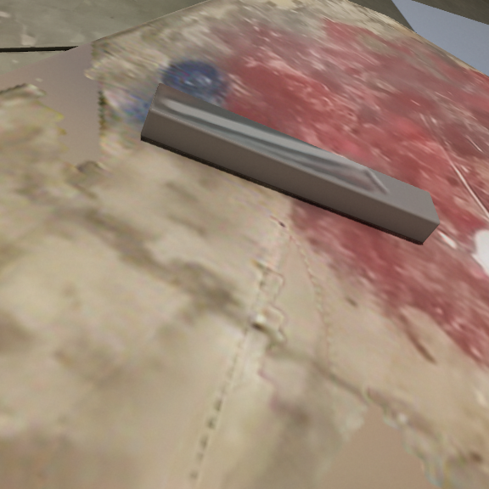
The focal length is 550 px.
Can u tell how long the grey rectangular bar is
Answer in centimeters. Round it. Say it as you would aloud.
six centimetres
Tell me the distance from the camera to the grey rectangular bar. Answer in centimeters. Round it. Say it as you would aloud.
eleven centimetres
